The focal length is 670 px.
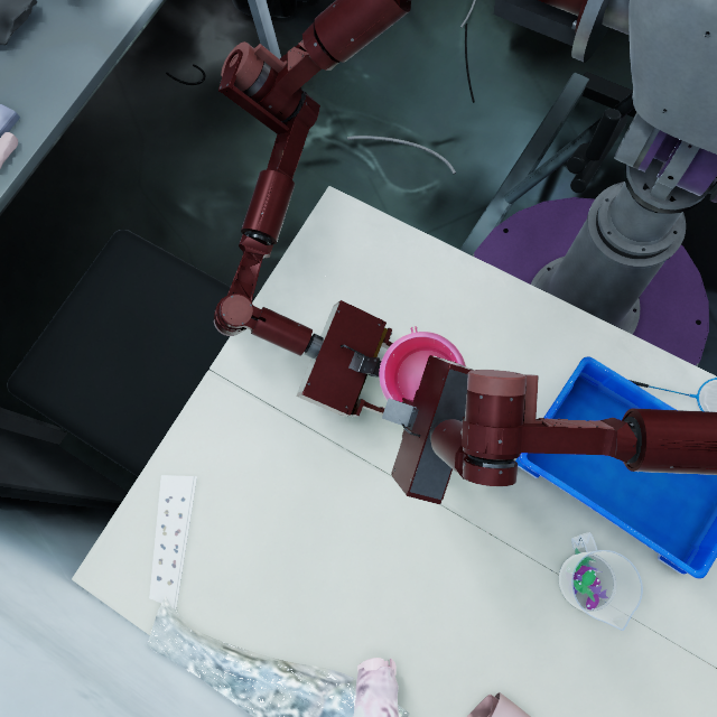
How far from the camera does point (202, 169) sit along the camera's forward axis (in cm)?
210.5

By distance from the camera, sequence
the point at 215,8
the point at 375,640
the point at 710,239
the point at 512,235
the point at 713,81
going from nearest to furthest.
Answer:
the point at 713,81 → the point at 375,640 → the point at 512,235 → the point at 710,239 → the point at 215,8

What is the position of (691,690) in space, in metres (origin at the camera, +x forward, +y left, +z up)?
(0.961, -0.480, -0.478)

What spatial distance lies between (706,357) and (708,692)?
1059 mm

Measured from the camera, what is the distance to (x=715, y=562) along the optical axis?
100.4cm

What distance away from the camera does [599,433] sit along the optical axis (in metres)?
0.616

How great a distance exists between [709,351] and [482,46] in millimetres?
1169

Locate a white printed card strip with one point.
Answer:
(170, 520)

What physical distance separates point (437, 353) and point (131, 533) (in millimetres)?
582

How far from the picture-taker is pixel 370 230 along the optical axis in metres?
1.208

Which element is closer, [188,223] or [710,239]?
[710,239]

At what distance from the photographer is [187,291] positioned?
58.97 inches

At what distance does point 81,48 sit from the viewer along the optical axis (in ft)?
4.430

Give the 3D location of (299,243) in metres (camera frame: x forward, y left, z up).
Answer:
(1.214, 0.107, 0.209)

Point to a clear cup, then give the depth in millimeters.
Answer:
(607, 612), 963 millimeters

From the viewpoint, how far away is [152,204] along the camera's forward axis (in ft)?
6.848

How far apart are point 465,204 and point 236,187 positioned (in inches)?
27.78

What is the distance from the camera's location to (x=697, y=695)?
95.9cm

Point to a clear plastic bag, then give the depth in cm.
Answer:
[305,694], 98.9 cm

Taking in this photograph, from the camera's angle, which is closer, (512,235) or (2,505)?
(2,505)
